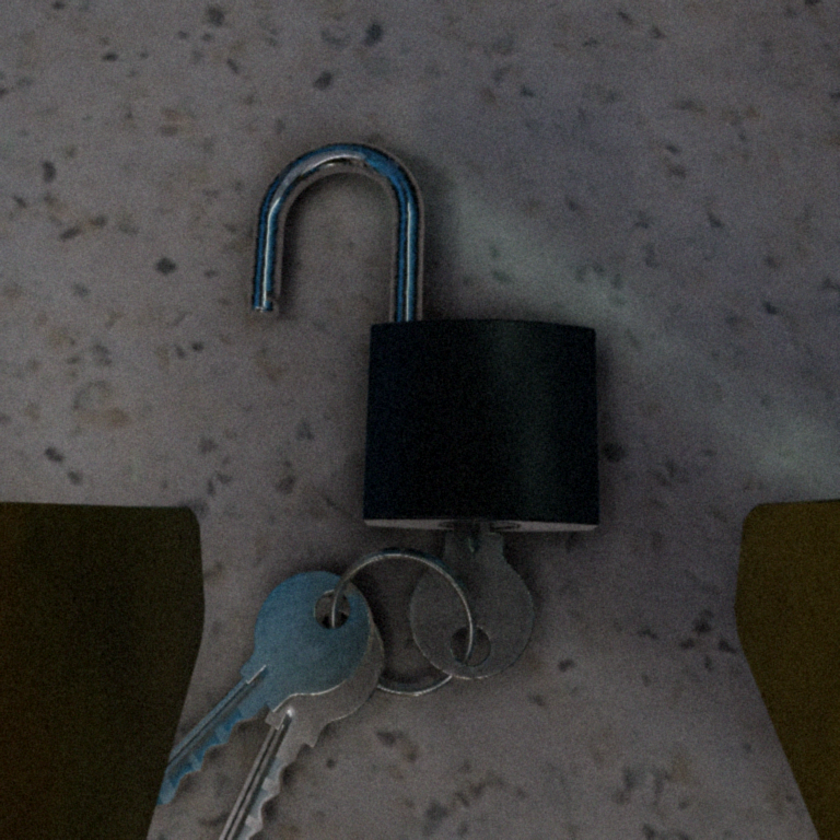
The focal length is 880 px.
I need the distance from the fingertips to the keys. Report lengths in centimeters. Format: JSON
Answer:
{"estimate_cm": 3.8}
My fingers vs the black padlock at (493, 427): how far apart, left to right (centimeters)? Format: JSON Use signs: + is right.
Answer:
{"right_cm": 0.5}
Looking at the wrist camera feed, what's the up/down separation between the black padlock at (493, 427) and the gripper's pointing line (centimeters)? Format: JSON Positive means up.
Answer:
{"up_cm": 0.9}
In the approach direction, what's the distance between the fingertips and the black padlock at (493, 427) (centimeters)? Format: JSON
Answer:
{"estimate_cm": 2.8}
Left of the end effector or right of it, where's the surface at (144, 133)? Format: JSON
Answer:
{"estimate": "left"}
How far is the surface at (786, 146) from the fingertips, broken down into sideways, up-down and forward-back (centimeters)? Format: JSON Positive means right and up and forward.
Answer:
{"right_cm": 5.4, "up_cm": 4.6, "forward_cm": 6.3}
Gripper aimed at the surface at (757, 209), within 5 cm? Format: JSON
Answer:
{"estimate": false}
